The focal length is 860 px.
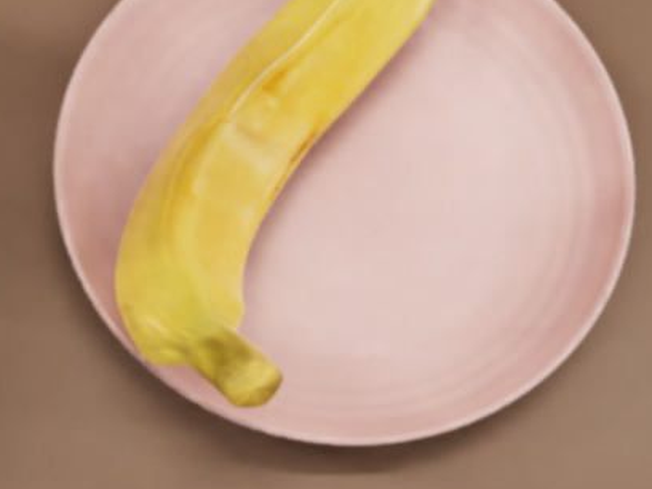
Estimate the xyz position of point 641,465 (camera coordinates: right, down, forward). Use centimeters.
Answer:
(11.1, 7.8, 29.2)

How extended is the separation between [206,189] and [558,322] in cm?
12.7

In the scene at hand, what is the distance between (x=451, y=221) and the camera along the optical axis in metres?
0.316

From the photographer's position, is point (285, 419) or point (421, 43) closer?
point (285, 419)

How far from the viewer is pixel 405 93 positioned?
1.093ft

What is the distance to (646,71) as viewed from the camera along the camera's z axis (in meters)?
0.344

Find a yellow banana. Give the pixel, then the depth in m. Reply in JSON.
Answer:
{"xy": [344, 47], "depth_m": 0.302}

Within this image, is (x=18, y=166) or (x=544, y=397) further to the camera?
(x=18, y=166)

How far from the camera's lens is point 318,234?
1.025 ft

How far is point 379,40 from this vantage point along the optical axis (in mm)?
307

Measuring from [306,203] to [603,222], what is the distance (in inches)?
4.25

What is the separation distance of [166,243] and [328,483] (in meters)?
0.098

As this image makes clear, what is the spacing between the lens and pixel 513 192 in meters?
0.322

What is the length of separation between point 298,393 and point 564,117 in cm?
14.5

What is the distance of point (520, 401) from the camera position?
0.979 feet

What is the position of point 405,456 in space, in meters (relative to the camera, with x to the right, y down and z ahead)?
(0.027, 0.073, 0.291)

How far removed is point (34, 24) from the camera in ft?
1.118
